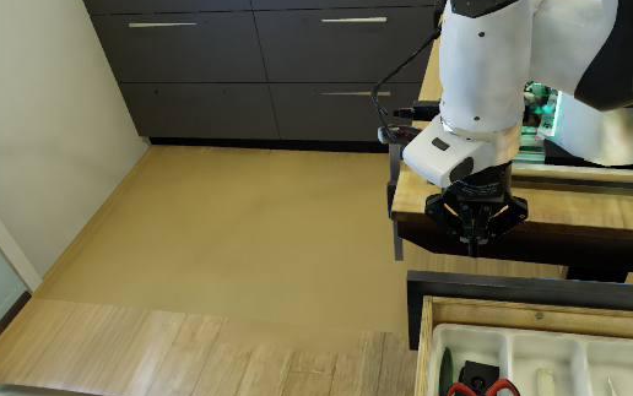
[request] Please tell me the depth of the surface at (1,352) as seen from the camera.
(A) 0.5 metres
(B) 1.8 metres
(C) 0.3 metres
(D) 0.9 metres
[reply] (B) 1.8 metres
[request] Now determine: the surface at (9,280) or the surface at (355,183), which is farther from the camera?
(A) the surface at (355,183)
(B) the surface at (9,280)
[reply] (A) the surface at (355,183)
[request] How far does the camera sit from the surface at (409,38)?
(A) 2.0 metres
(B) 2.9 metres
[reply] (A) 2.0 metres
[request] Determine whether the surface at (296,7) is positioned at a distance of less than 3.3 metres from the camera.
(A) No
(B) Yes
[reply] (B) Yes
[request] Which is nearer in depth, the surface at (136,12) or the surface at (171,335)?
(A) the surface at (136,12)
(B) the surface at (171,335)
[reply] (B) the surface at (171,335)
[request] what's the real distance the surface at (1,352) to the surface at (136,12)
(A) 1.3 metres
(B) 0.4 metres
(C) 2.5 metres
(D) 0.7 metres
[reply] (A) 1.3 metres
